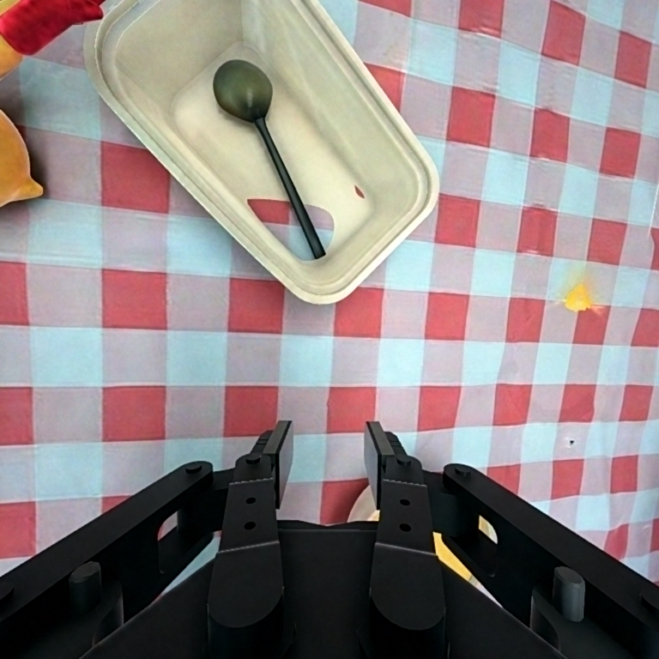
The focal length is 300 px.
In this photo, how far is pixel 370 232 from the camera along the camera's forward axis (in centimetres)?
20.8

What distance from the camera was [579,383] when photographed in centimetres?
29.9

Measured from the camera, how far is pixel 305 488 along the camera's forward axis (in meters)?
0.24

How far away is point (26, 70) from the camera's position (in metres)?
0.18

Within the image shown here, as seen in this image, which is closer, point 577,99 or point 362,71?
point 362,71

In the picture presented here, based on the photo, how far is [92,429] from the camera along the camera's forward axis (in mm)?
207

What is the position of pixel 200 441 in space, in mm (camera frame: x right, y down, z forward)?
(-97, 84, 224)

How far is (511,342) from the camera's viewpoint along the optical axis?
0.890 ft

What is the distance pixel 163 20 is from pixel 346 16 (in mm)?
127

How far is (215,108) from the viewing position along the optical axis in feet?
0.65

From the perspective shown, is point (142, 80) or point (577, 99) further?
point (577, 99)

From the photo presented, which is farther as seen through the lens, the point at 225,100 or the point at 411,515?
the point at 225,100

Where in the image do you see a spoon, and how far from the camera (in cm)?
(244, 82), 18.5 cm

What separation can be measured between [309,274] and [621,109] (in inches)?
12.85

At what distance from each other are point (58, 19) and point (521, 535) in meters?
0.22

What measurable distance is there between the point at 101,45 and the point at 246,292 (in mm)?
141

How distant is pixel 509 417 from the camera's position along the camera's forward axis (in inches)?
11.12

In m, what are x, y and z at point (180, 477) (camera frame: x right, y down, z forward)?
(-0.047, 0.047, 0.095)
